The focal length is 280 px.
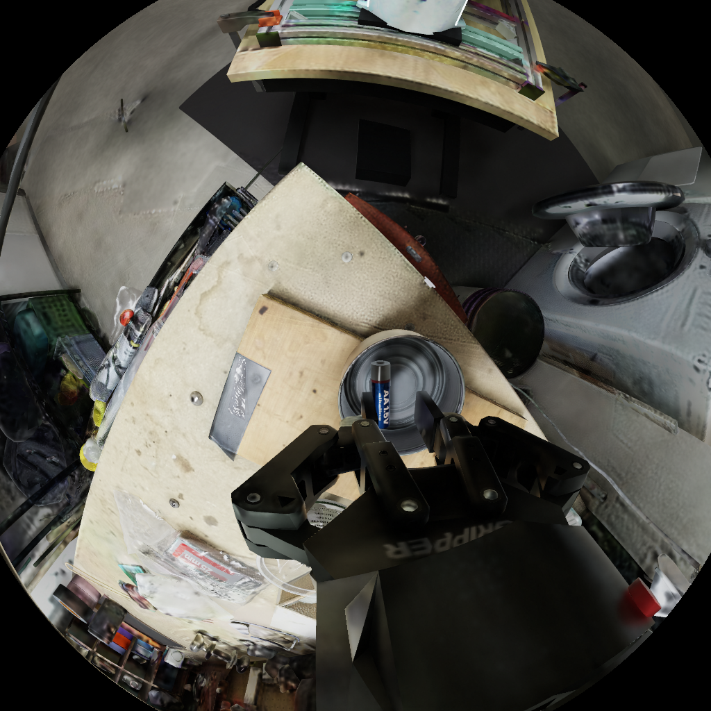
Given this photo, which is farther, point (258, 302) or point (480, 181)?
point (480, 181)

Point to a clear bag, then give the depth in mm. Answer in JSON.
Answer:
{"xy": [154, 526], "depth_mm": 267}

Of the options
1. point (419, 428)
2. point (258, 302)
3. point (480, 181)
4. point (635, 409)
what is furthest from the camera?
point (480, 181)

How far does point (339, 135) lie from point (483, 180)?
0.656 m

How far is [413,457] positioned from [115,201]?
1.730 metres

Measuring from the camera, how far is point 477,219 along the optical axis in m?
1.033

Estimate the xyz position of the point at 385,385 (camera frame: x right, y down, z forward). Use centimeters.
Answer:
(2.1, 2.1, 19.5)

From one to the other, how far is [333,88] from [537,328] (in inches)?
32.14

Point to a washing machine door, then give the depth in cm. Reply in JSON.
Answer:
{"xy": [625, 205], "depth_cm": 37.9}

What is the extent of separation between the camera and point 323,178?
38.48 inches

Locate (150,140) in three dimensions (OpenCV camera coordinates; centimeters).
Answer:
(-105.5, -110.5, 85.5)

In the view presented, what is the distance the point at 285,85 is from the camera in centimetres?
36.4

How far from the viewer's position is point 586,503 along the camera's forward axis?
33.3cm

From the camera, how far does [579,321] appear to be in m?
0.578

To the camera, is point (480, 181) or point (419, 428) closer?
point (419, 428)

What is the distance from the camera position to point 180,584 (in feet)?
0.944

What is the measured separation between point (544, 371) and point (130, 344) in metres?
0.956

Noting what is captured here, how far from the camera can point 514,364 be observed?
0.767 m

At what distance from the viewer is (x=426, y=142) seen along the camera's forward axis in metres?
0.942
